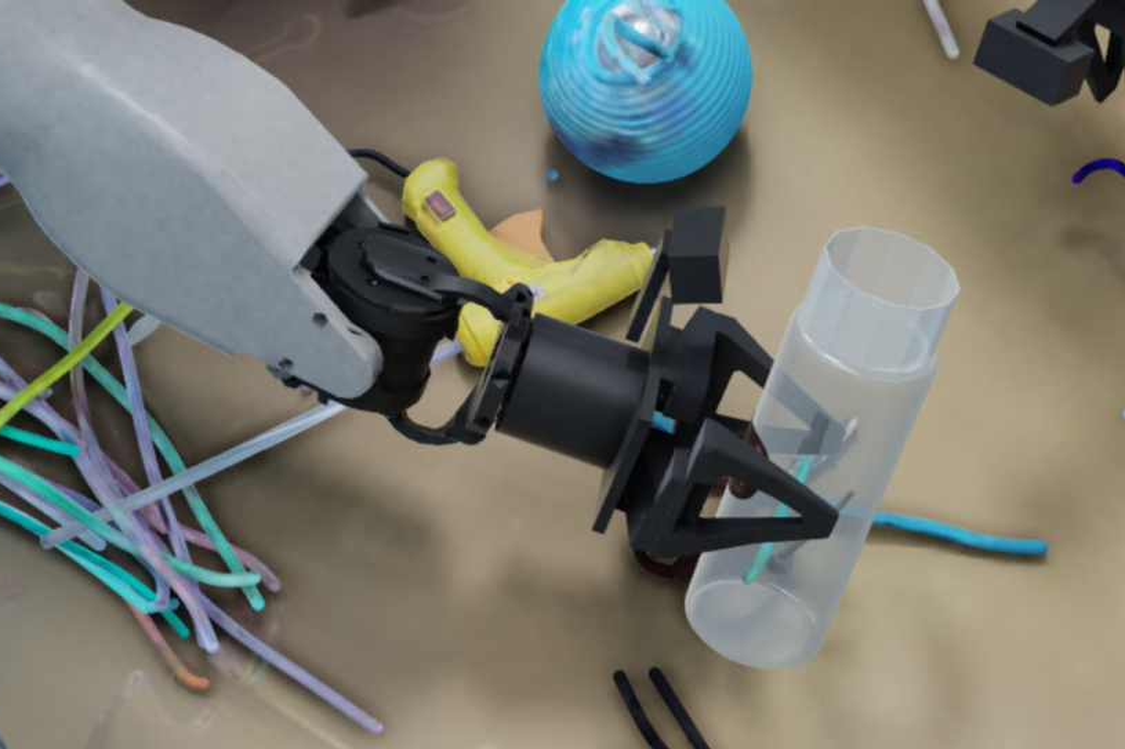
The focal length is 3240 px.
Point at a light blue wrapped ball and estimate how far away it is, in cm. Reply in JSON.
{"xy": [649, 124], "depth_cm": 154.2}
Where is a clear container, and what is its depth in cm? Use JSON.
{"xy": [856, 428], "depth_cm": 141.2}
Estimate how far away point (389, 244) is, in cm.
142.9
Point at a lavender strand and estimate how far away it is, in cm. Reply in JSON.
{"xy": [152, 475], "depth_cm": 156.4}
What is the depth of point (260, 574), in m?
1.55
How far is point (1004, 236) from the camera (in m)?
1.62
